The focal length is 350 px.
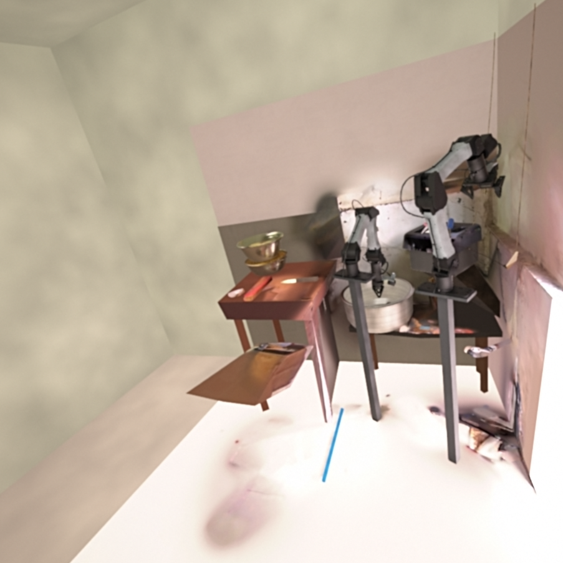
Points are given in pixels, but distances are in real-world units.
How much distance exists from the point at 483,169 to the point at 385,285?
3.434ft

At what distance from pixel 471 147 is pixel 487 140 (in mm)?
107

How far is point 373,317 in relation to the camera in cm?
188.6

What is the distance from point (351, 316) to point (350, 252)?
494 mm

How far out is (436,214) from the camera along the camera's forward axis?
118.3 cm

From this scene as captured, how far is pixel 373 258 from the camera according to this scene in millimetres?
1897

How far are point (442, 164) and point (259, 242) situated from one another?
1373 millimetres

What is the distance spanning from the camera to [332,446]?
1.890m

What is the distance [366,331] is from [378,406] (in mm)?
504

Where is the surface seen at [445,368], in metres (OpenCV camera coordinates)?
(0.706, 0.376, 1.462)

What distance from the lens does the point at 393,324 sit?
1894 millimetres

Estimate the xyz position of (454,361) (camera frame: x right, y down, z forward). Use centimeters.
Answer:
(74.1, 34.1, 145.1)

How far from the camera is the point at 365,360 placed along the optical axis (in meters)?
1.856

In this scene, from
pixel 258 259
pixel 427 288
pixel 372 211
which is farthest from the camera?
pixel 258 259

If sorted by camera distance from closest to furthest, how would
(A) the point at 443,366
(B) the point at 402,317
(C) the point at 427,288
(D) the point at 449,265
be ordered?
(D) the point at 449,265 < (C) the point at 427,288 < (A) the point at 443,366 < (B) the point at 402,317

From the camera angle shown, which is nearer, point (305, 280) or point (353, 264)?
point (353, 264)

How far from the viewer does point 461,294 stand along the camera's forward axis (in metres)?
1.262

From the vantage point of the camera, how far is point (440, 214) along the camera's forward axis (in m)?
1.191

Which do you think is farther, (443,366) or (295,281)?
(295,281)

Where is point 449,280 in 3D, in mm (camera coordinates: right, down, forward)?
(641, -5, 1294)

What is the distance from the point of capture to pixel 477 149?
1.185 metres

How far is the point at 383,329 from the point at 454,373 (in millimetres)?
496

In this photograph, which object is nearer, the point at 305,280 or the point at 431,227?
the point at 431,227
